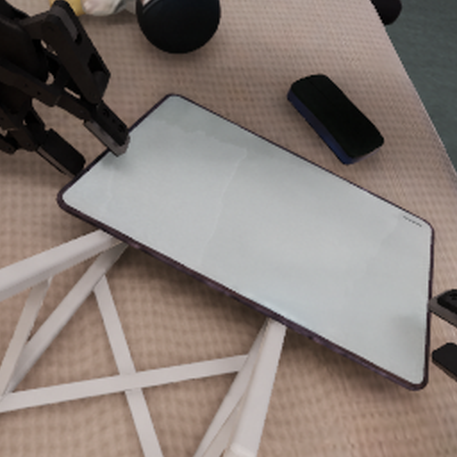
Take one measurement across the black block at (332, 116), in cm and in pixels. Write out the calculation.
Actual size ≈ 11.6 cm
Endpoints: (298, 80), (370, 156)
Size in pixels = √((370 - 298)² + (156 - 80)²) = 105 px
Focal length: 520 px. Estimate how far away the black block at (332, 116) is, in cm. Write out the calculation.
Distance from the camera = focal length · actual size / size in pixels = 520 · 11.6 / 105 = 57.4 cm
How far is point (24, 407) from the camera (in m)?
0.344
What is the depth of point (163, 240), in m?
0.378
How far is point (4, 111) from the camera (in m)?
0.363
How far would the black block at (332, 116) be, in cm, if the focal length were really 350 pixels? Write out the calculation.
Distance from the camera = focal length · actual size / size in pixels = 350 · 11.6 / 105 = 38.7 cm
